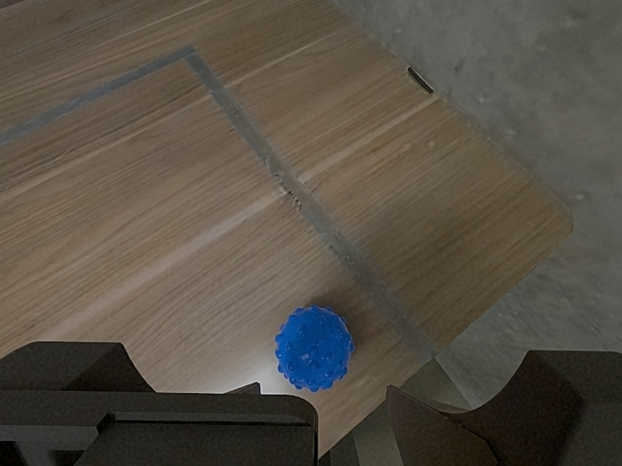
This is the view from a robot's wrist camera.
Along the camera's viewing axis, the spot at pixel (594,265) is 254mm out.
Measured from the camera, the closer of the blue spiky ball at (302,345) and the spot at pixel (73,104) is the blue spiky ball at (302,345).
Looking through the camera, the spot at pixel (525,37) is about 205mm away.
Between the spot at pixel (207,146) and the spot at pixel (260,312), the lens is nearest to the spot at pixel (260,312).
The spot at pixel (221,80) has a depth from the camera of 331mm.
